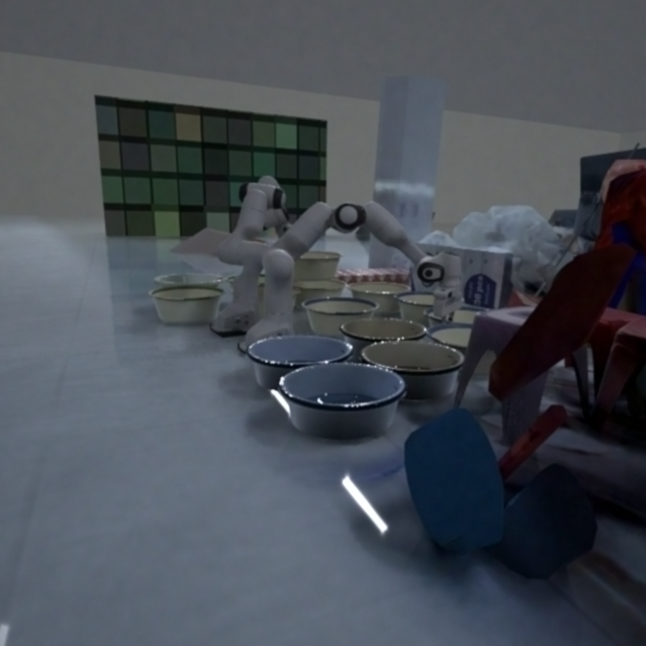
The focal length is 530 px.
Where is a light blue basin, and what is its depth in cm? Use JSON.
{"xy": [317, 409], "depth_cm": 129.9}
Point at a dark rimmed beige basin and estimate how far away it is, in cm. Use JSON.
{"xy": [422, 378], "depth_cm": 160.2}
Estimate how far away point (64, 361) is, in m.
1.907
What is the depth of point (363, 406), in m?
1.303
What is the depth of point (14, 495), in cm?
107.2
